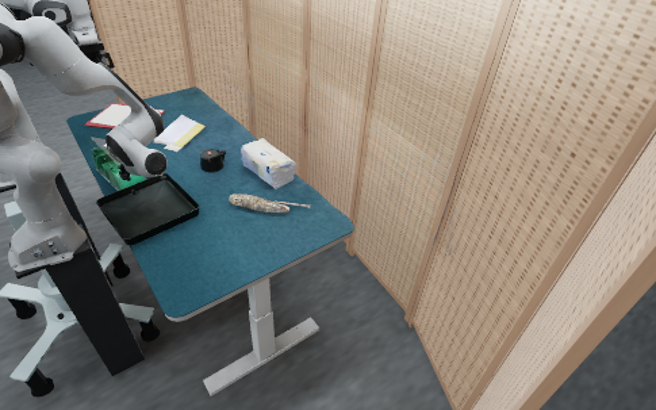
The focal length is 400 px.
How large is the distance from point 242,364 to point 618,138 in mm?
1526

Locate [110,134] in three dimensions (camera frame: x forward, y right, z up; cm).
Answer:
(111.2, -62.5, 20.1)

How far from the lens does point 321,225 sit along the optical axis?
1.40 m

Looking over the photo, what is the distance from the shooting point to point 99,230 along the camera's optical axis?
2304 mm

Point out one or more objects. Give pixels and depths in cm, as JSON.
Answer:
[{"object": "black tray", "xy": [154, 203], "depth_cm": 143.5}]

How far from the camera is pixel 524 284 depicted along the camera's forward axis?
3.725 ft

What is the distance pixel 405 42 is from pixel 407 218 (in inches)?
27.18

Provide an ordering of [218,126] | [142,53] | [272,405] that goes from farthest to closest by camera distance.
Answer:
[142,53]
[218,126]
[272,405]

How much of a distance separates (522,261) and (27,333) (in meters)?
2.09

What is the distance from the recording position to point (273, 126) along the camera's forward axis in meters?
2.50

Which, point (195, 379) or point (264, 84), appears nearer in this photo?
point (195, 379)

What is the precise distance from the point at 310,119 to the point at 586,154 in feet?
4.90

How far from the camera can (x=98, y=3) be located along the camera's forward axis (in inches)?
88.38

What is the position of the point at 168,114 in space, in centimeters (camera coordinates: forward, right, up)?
(195.5, -79.8, 45.0)

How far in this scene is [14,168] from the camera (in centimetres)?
98.0

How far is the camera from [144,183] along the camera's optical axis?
58.41 inches

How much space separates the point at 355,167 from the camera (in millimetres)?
1957

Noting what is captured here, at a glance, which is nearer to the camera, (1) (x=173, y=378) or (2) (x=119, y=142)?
(2) (x=119, y=142)
